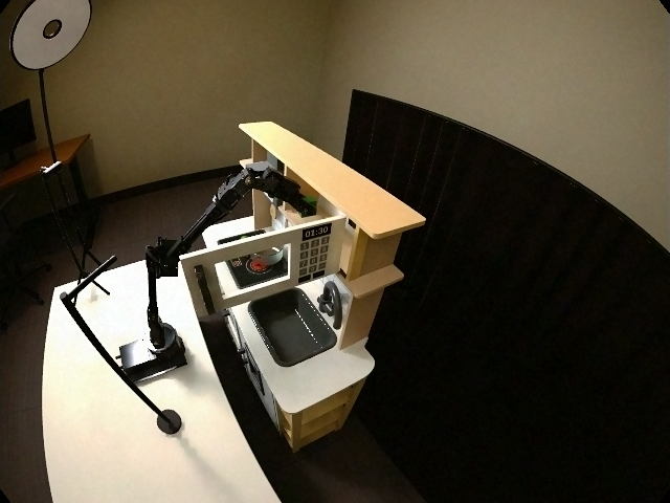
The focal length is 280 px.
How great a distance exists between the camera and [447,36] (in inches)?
52.89

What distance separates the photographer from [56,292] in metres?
0.763

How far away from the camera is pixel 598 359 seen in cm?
69.5

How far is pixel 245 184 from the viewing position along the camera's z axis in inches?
20.80

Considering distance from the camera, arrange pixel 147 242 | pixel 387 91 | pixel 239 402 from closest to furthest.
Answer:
pixel 239 402, pixel 147 242, pixel 387 91

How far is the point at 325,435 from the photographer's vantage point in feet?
3.193

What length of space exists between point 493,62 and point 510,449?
2.017 metres

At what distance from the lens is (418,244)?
4.895ft

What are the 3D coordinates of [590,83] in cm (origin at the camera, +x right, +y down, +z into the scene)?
(122.8, -80.6, 78.0)

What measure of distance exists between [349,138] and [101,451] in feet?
6.068

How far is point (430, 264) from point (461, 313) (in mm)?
316

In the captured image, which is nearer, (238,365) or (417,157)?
(238,365)

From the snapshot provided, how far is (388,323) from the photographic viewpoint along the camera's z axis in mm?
1481

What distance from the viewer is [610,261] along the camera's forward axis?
655 millimetres

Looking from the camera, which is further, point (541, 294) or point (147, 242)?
point (147, 242)

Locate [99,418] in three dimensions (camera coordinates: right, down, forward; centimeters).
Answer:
(-65.2, 46.3, 49.2)

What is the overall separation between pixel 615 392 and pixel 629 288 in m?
0.432
